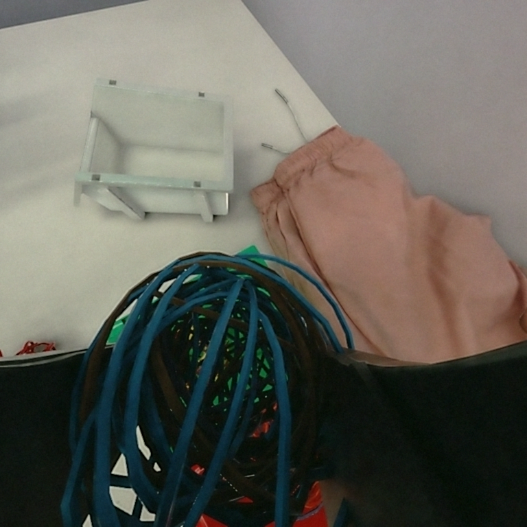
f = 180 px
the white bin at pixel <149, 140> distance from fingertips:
29 centimeters
